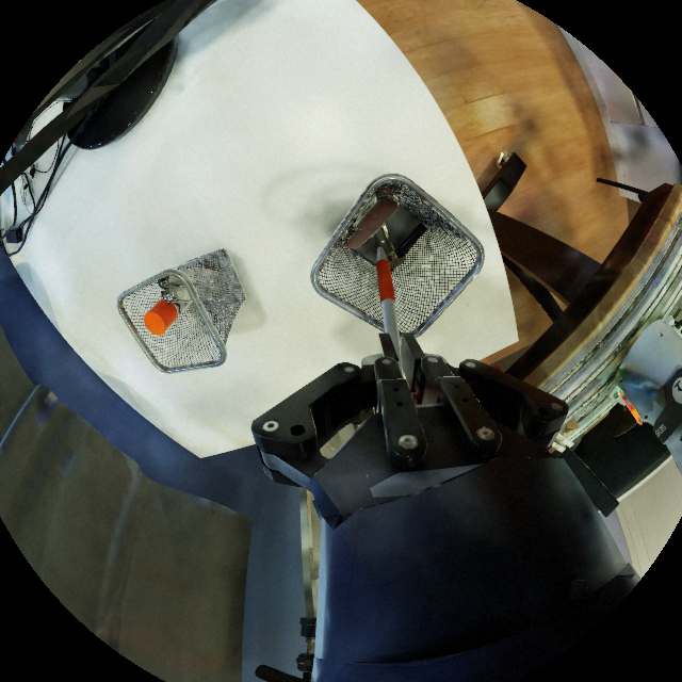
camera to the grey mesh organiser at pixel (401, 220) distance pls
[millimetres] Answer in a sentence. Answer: I'd say 247 mm.
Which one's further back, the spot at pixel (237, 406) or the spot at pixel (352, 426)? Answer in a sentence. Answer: The spot at pixel (352, 426) is further away.
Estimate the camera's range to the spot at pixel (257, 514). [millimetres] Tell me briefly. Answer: Looks like 642 mm.
